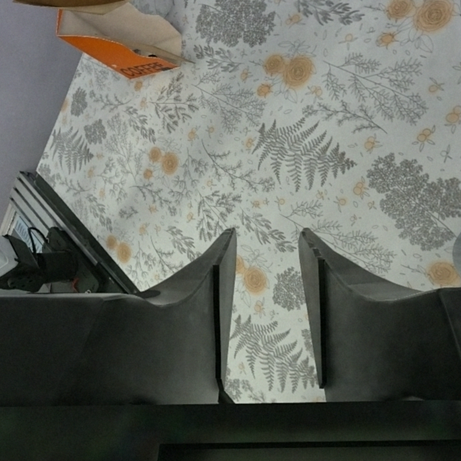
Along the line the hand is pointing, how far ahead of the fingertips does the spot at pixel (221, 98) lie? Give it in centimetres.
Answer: Roughly 37.3 cm.
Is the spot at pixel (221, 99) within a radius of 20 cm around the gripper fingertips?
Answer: No
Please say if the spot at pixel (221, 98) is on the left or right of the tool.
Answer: That's left.
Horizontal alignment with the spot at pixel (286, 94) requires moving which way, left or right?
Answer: From what I can see, right.
